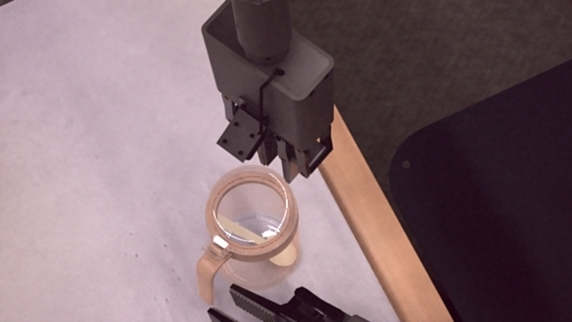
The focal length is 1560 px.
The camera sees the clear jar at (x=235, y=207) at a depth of 4.4 ft.
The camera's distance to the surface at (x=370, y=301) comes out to 4.6 ft.
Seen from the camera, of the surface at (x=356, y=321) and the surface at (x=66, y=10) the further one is the surface at (x=66, y=10).
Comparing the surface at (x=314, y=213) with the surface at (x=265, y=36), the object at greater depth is the surface at (x=314, y=213).
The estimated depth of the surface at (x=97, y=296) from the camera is 4.7 ft.
